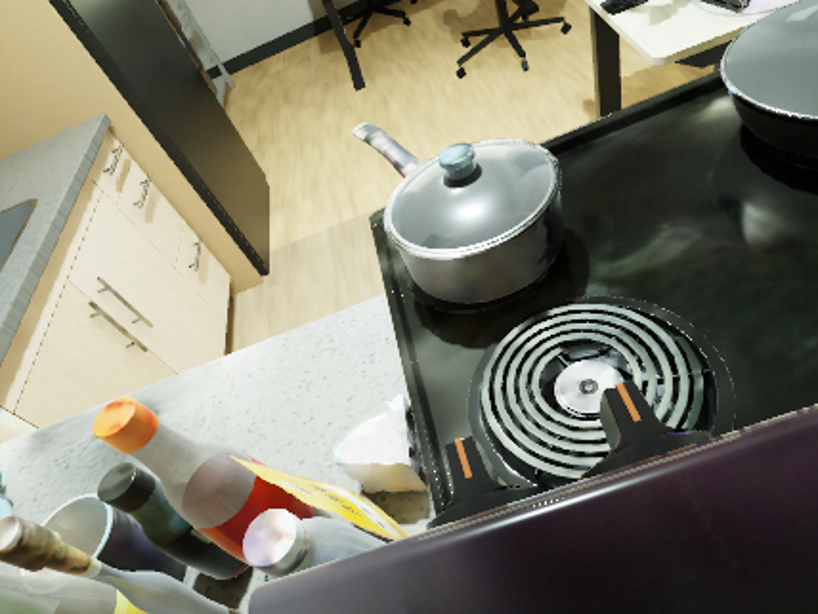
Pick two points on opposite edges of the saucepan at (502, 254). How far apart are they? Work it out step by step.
Real size ≈ 16.6 cm
Edge pixels: (416, 283), (563, 234)
Size in the image = √((563 − 416)² + (283 − 234)²) = 155 px
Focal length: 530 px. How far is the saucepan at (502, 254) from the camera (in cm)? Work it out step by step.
Depth = focal length × real size ÷ size in the image = 530 × 16.6 ÷ 155 = 56.8 cm
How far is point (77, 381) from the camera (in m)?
1.219
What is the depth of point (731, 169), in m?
0.603
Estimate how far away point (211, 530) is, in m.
0.410
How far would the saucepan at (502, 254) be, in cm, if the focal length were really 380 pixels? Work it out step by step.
Depth = focal length × real size ÷ size in the image = 380 × 16.6 ÷ 155 = 40.7 cm
